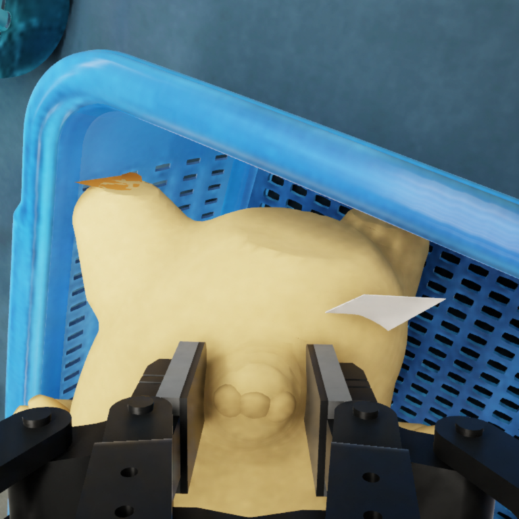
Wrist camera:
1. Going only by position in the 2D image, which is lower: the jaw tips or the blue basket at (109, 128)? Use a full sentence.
In the 2D image, the jaw tips appear lower than the blue basket at (109, 128).
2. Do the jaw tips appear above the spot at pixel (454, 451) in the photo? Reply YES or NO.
YES.
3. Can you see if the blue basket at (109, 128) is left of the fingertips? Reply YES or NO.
YES
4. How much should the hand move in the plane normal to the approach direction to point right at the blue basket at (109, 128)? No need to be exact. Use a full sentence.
It's 5 centimetres to the left and 7 centimetres up in the gripper's frame.
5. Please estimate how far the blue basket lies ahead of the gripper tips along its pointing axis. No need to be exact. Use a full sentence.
Moving straight along its axis, the tool tip reaches the level of the blue basket after 6 centimetres.
